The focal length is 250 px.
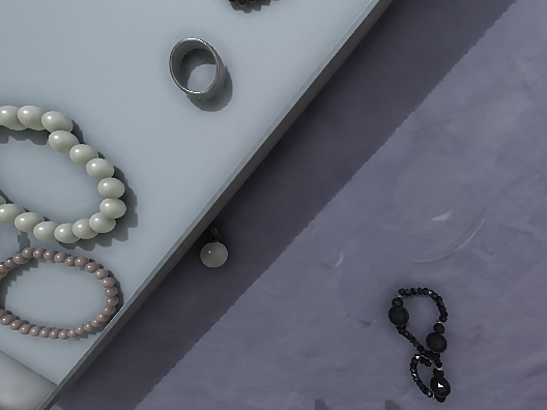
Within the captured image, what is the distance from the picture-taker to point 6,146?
145 millimetres

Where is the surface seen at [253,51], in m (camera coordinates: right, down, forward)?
(-0.006, -0.066, 0.118)

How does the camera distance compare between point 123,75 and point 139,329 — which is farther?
point 139,329

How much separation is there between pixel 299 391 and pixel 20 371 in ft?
0.54

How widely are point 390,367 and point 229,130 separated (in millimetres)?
159

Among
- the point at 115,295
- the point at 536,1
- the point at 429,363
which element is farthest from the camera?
the point at 115,295

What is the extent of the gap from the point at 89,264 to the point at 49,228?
0.02 m

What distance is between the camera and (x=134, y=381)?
0.16 metres

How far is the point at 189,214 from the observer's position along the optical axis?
134 mm

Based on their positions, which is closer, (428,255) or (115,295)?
(428,255)

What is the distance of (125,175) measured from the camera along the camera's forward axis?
5.38 inches

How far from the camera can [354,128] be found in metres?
0.12

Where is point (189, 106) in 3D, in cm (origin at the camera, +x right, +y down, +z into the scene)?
(-3.6, -4.4, 12.7)

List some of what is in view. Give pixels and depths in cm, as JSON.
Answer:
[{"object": "ring", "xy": [186, 46], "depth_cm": 11.9}, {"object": "white bead bracelet", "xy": [81, 154], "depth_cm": 12.9}, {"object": "black bead bracelet", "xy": [433, 354], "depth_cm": 11.9}, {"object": "pearl earring", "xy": [210, 251], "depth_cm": 12.5}, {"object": "small bead bracelet", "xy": [10, 320], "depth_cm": 15.7}]

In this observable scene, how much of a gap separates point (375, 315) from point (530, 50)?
0.479 ft

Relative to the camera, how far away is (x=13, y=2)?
133 millimetres

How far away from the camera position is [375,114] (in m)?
0.12

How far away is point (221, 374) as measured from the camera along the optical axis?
15.0cm
